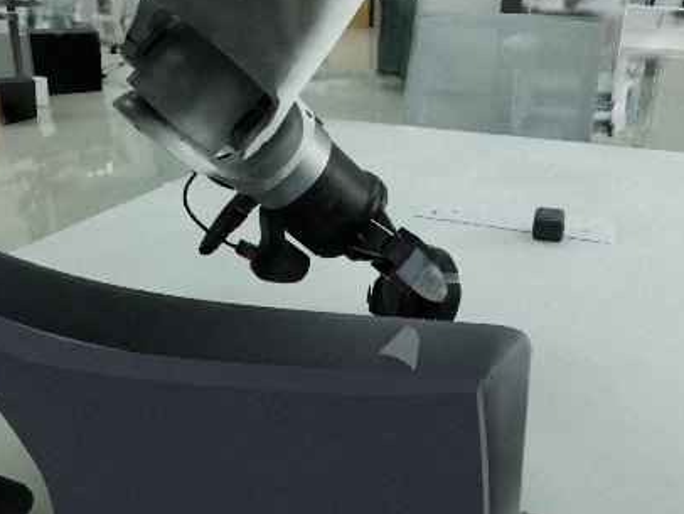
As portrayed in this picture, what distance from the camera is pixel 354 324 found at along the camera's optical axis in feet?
1.16

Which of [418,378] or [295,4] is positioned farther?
[295,4]

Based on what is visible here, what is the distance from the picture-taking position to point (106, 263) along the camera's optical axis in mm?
908

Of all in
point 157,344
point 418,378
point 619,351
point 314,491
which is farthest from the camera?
point 619,351

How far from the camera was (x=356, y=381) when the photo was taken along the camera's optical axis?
0.32 meters

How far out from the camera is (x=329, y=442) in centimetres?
35.3

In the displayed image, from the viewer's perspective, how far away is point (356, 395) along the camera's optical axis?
31.5 centimetres

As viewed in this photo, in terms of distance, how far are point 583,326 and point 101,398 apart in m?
0.55

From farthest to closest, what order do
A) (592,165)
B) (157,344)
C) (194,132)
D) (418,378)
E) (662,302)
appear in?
(592,165) > (662,302) > (194,132) > (157,344) > (418,378)

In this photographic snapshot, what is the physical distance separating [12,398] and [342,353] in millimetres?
247

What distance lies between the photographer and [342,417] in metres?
0.33

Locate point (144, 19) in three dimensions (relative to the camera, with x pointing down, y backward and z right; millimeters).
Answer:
(-148, -435, -123)

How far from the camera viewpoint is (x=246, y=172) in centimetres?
49.0

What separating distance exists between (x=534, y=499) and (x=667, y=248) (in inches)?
22.76

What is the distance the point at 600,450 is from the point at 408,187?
721mm

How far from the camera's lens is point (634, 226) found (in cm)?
103.1

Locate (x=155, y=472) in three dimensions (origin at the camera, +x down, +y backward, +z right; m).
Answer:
(0.132, -0.427, -0.114)

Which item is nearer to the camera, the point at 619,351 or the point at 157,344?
the point at 157,344

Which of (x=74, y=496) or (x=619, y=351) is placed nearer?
(x=74, y=496)

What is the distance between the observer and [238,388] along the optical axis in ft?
1.05

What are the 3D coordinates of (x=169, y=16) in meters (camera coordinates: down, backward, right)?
(-0.156, -0.454, -0.112)

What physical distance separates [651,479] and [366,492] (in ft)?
0.86

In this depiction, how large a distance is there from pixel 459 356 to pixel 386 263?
0.20m
